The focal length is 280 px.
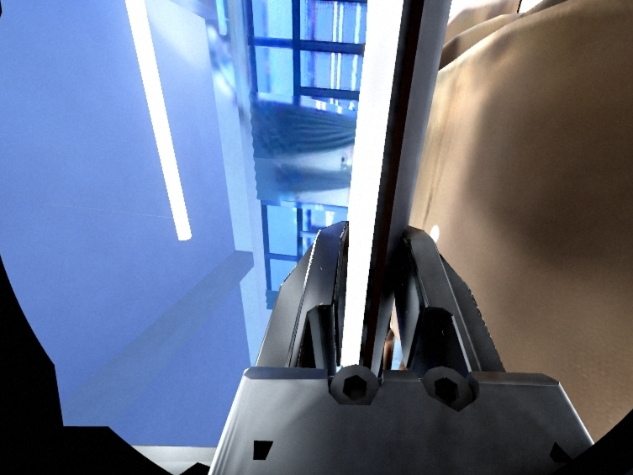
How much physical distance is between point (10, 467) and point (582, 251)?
0.760 feet

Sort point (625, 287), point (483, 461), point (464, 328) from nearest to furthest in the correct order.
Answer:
point (483, 461) < point (464, 328) < point (625, 287)

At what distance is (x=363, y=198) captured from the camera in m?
0.145

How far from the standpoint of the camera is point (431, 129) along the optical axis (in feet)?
1.084

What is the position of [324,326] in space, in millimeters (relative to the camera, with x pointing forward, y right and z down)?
(62, 3, 20)

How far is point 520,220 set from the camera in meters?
0.194

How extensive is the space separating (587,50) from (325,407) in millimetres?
242

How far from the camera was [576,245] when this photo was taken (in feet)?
0.513

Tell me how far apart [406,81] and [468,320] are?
5.55 inches

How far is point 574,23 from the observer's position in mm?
156

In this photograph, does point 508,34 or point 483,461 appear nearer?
point 483,461

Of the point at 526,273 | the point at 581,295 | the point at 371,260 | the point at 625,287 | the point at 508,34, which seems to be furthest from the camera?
the point at 508,34

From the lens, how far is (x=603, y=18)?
5.52 inches

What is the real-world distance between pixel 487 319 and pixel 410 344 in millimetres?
221

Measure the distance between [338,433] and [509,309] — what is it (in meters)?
0.249

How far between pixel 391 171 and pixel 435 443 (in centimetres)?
16.4

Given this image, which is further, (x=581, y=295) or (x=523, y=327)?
(x=523, y=327)

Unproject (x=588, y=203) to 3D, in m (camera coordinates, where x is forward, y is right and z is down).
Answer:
(0.149, 0.170, -0.021)

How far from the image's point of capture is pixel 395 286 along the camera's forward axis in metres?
0.090

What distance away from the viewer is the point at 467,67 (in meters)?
0.278

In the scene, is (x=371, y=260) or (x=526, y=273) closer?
(x=371, y=260)

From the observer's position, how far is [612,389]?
13.9 cm

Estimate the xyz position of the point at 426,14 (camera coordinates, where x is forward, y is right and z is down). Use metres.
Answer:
(0.053, 0.022, -0.043)
